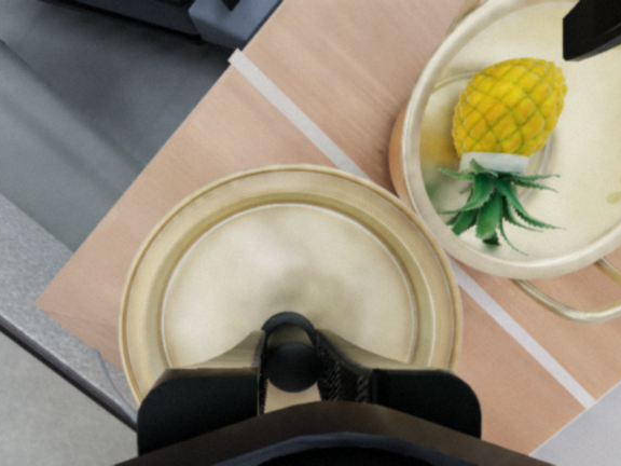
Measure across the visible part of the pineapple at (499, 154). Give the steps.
True size ≈ 12.0 cm
Opposite edges: (496, 245), (503, 60)
Size in pixels = sqrt((503 - 496)^2 + (245 - 60)^2) = 185 px
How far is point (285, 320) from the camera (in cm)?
13.6
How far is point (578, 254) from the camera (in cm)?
17.8
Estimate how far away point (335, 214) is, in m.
0.142
